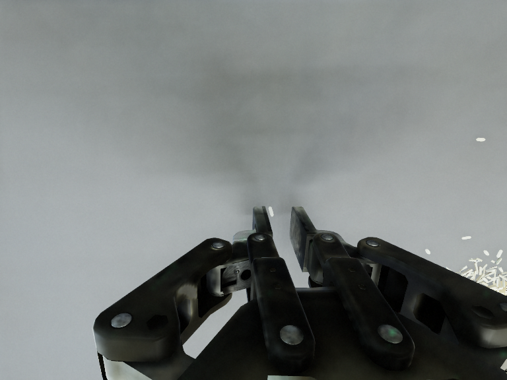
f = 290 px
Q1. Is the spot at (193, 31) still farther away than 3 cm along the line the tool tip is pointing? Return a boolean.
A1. False

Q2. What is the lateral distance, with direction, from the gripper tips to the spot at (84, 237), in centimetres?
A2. 12.1 cm to the left.

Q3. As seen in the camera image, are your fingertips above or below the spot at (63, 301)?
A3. Above.

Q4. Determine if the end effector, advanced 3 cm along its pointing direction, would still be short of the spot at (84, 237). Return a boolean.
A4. False

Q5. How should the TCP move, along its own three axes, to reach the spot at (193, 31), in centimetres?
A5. 4.5 cm to the left, 10.2 cm up and 1.6 cm forward.

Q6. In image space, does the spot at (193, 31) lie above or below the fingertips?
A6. Above.

